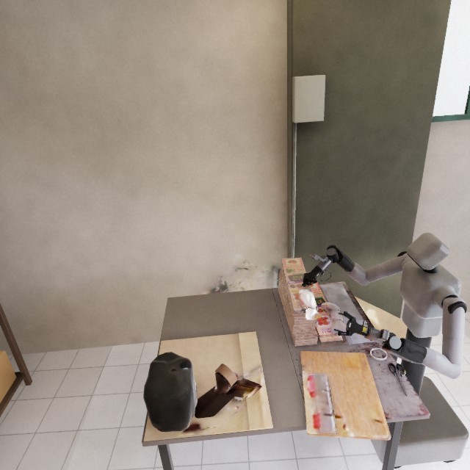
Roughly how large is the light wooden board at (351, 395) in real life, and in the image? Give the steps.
Real size ≈ 34.8 cm
Endpoints: (304, 399), (378, 393)
Apparent size = sqrt((378 - 304)^2 + (399 - 393)^2) = 74 px
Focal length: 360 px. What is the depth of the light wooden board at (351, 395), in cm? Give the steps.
Distance = focal length * real size / apparent size = 360 * 34.8 / 74 = 169.3 cm
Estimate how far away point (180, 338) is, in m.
2.129
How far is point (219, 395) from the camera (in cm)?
167.1
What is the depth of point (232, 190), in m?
2.794
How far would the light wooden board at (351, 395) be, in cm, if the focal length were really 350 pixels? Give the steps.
Distance = focal length * real size / apparent size = 350 * 34.8 / 74 = 164.6 cm
